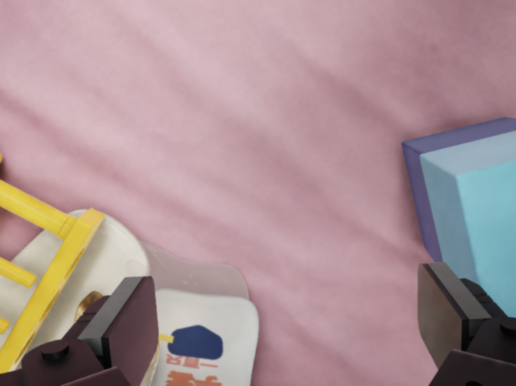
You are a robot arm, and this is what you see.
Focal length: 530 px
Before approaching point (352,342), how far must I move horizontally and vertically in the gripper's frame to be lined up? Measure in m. Right by 0.04 m; down by 0.11 m
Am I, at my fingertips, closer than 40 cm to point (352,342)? Yes
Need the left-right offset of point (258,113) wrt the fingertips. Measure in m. Left by 0.02 m
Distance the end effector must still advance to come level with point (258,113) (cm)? 19 cm
